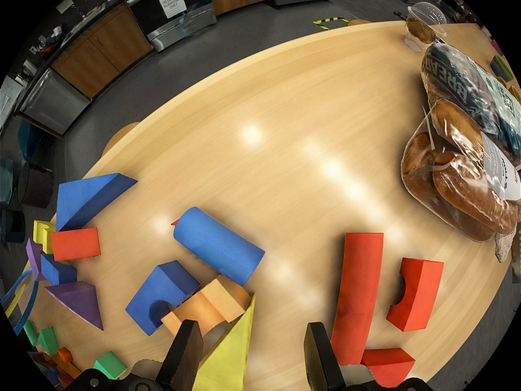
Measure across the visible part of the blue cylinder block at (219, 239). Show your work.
Real size ≈ 3.6 cm
Endpoints: (205, 262), (228, 227)
Size in the image = √((228 - 205)² + (262 - 227)²) = 42 px
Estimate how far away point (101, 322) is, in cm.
17.0
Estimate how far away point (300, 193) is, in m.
0.188
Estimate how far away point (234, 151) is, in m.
0.200
